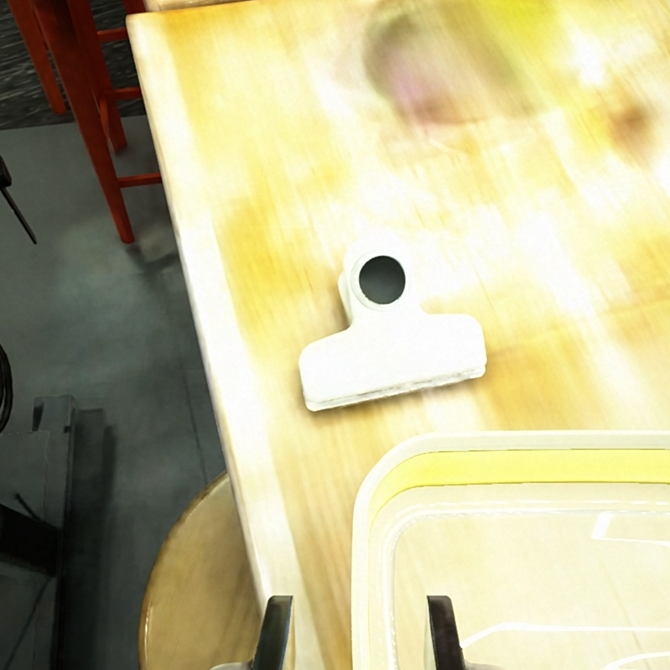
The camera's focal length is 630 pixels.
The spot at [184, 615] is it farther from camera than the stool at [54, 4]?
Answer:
no
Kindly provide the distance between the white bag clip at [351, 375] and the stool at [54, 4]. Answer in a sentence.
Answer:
Measured point to point, the white bag clip at [351, 375] and the stool at [54, 4] are 98.0 cm apart.
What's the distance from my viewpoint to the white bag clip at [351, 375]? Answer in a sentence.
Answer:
The distance between the lens and the white bag clip at [351, 375] is 28.5 cm.
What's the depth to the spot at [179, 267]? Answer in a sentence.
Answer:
The depth at the spot at [179, 267] is 147.2 cm.
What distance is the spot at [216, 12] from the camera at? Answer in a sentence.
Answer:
From where the picture was taken, the spot at [216, 12] is about 42.6 cm away.
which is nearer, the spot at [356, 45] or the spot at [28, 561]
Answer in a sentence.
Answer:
Between the spot at [28, 561] and the spot at [356, 45], the nearer to the camera turns out to be the spot at [356, 45].
